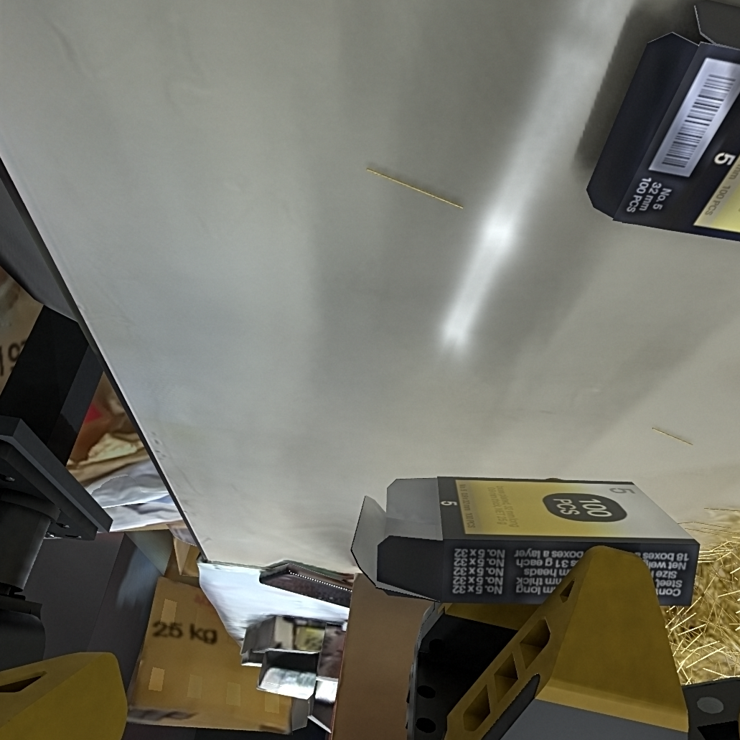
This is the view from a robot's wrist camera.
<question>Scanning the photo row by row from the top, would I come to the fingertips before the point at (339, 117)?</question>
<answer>No.</answer>
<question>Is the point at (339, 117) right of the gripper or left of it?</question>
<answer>Left.</answer>
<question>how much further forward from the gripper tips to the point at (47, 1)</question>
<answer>102 mm.</answer>
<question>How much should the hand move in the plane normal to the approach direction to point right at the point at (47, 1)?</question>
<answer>95 mm left, 110 mm up.</answer>
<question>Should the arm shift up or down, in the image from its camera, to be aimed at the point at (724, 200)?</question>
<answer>Up.</answer>
